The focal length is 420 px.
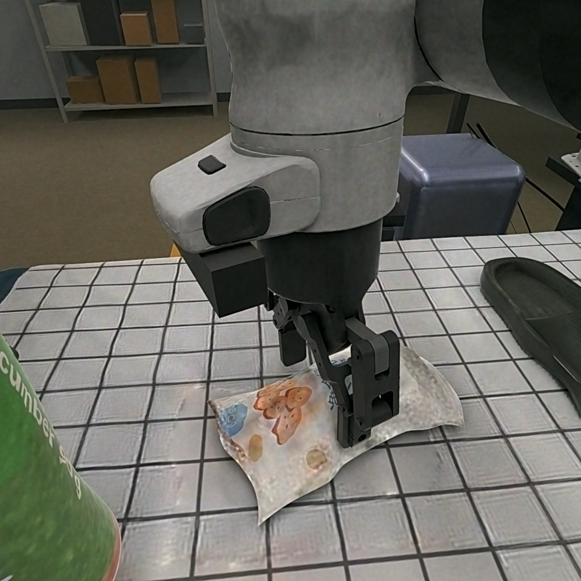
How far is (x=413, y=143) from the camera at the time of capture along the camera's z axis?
0.778 metres

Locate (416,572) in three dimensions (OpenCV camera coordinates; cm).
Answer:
(7.8, 17.3, 25.6)

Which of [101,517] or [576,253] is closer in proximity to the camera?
[101,517]

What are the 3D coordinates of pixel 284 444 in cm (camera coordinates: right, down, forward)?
(-0.4, 10.8, 29.3)

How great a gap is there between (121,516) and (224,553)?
75 millimetres

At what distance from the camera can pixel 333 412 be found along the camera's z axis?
30.2 centimetres

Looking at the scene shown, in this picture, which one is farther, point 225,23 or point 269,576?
point 269,576

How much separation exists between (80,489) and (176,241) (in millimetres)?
107

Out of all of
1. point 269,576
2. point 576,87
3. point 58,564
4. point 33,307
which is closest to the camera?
point 576,87

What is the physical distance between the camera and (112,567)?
0.602 ft

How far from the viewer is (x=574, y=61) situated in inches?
4.71

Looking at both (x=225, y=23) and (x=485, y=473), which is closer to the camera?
(x=225, y=23)

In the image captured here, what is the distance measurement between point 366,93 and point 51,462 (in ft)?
0.598

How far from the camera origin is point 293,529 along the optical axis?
0.903 ft

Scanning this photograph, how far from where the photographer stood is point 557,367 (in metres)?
0.369

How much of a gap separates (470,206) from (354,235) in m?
0.580

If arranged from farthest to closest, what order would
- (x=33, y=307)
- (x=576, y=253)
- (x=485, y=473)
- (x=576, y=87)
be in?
1. (x=576, y=253)
2. (x=33, y=307)
3. (x=485, y=473)
4. (x=576, y=87)

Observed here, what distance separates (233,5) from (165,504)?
11.60 inches

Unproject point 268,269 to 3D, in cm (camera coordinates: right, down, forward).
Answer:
(-1.3, -1.2, 23.7)

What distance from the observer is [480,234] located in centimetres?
75.2

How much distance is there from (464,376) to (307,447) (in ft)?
0.567

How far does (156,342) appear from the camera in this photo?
0.409 metres

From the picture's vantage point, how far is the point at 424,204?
0.698 metres
